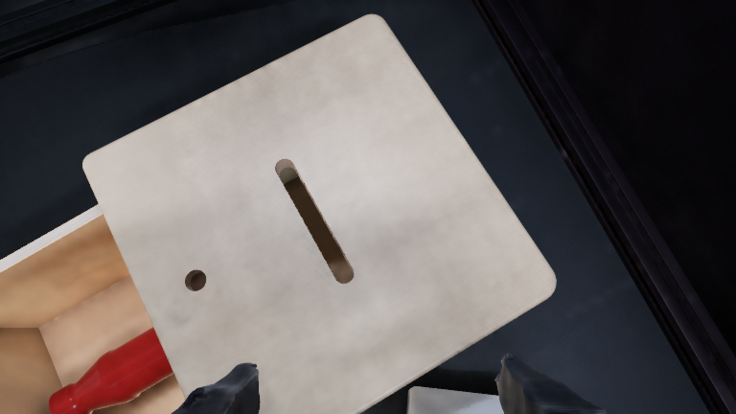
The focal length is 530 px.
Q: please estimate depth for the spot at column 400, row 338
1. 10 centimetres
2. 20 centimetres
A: 2
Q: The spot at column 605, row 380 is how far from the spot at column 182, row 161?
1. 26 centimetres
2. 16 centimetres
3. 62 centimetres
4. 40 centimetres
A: 1
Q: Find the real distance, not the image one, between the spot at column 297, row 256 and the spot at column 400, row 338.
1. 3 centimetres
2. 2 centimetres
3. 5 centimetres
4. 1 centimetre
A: 3
